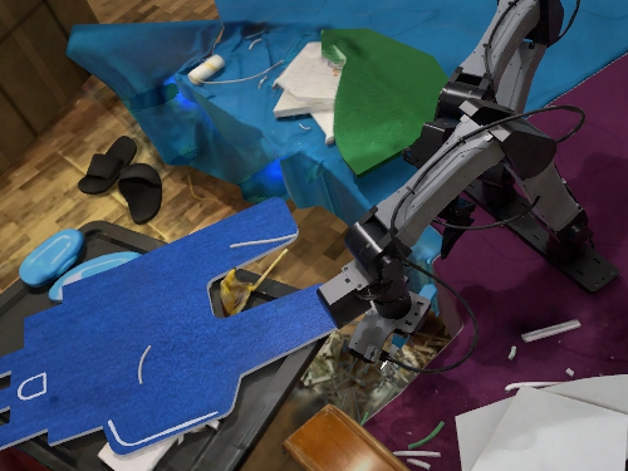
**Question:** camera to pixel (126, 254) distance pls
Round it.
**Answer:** Close to 1.5 m.

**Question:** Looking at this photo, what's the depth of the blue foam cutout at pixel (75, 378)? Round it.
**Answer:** About 1.3 m.

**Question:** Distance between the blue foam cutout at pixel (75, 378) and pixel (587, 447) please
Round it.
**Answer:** Somewhere around 1.0 m.

